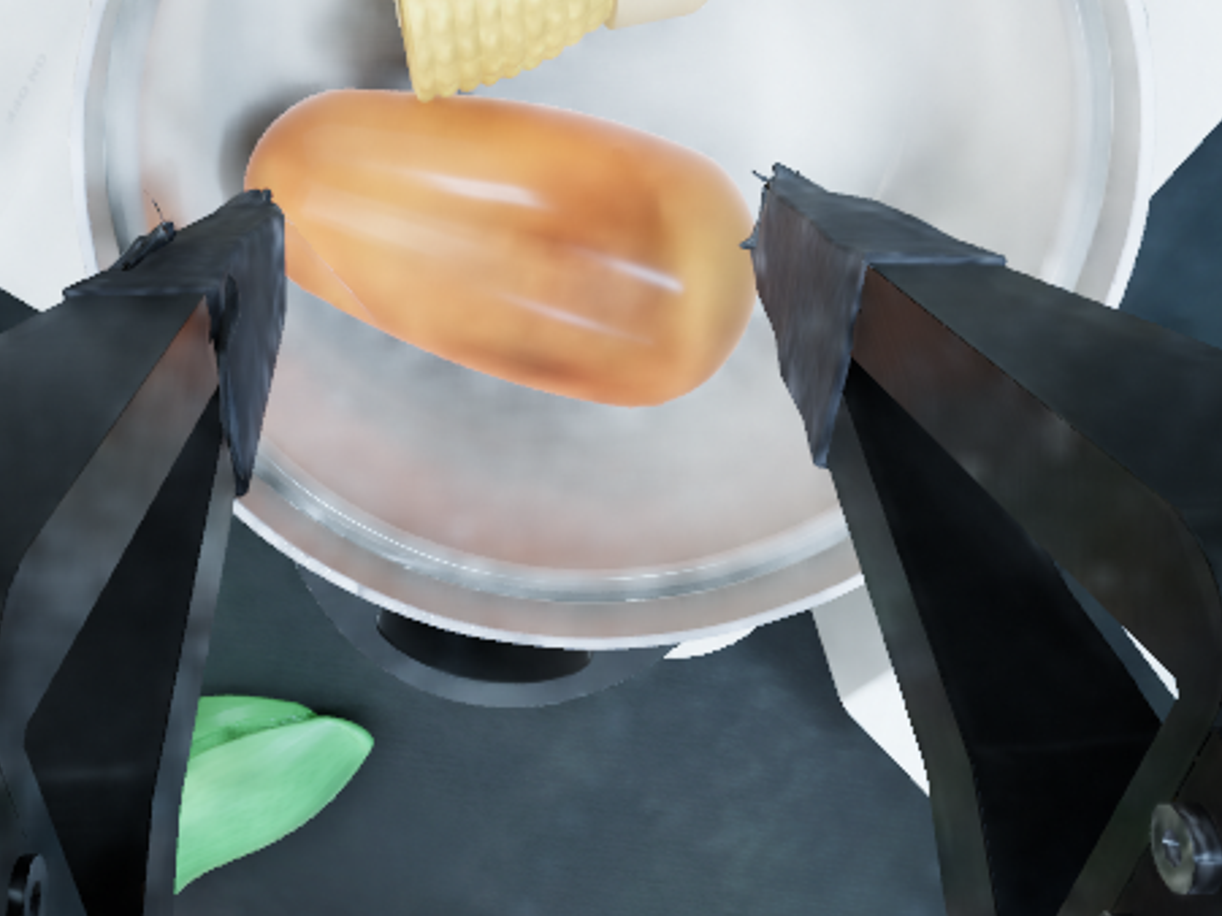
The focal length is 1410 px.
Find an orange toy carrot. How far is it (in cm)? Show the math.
Pixel: (589, 291)
Opposite edges: (468, 367), (534, 103)
Span in the image = √((534 − 468)² + (367 − 103)²) = 272 px
Actual span ≈ 3.5 cm
Depth = focal length × actual span ÷ span in the image = 1410 × 3.5 ÷ 272 = 18.1 cm
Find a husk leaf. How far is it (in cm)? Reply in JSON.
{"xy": [228, 724], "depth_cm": 28.7}
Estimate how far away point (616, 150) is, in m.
0.176
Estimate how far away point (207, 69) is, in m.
0.193
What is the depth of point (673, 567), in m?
0.180
